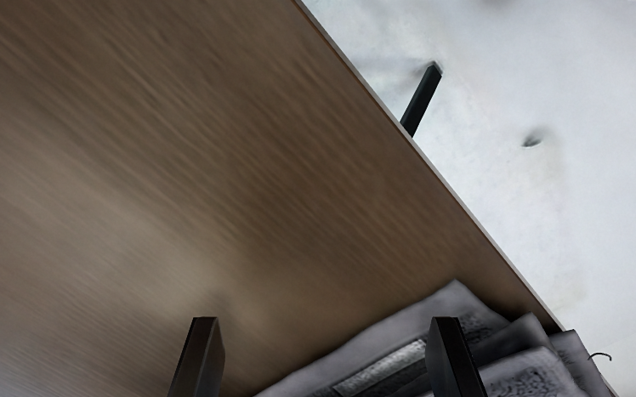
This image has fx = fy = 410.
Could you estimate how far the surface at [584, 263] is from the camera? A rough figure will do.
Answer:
Roughly 104 centimeters.
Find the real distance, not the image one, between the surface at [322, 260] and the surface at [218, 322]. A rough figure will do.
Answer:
It's about 4 centimeters.
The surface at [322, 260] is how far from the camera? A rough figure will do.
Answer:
It's about 14 centimeters away.
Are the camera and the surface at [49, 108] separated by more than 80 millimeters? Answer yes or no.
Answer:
Yes
